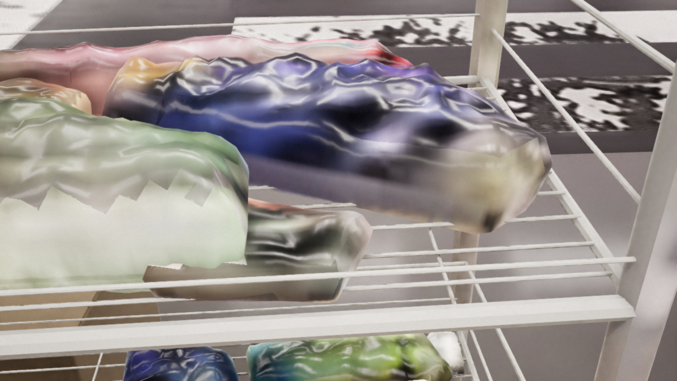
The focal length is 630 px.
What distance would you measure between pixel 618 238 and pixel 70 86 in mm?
1288

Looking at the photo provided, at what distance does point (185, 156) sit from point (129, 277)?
0.06 m

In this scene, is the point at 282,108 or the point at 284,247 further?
the point at 282,108

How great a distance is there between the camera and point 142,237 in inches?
9.97

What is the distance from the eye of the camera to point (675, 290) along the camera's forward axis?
260 millimetres

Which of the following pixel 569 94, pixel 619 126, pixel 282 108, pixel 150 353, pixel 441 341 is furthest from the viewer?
pixel 569 94

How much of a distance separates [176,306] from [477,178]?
1023mm

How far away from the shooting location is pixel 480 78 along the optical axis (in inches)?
18.76

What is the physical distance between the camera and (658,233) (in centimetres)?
24.4

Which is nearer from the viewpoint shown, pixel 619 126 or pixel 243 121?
pixel 243 121

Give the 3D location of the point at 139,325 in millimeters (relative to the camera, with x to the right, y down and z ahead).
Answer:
(-81, 55, 256)

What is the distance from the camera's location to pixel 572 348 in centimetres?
112.8

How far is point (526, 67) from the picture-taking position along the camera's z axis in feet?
1.28

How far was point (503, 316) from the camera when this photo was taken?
26.2 centimetres

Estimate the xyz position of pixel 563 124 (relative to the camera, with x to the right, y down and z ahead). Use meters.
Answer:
(0.671, -0.198, 1.878)

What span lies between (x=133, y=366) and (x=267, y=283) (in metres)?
0.32

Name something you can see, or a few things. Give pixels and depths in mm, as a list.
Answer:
- white wire rack (636,322): 267 mm
- purple snack bag (315,143): 317 mm

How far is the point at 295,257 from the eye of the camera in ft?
0.87
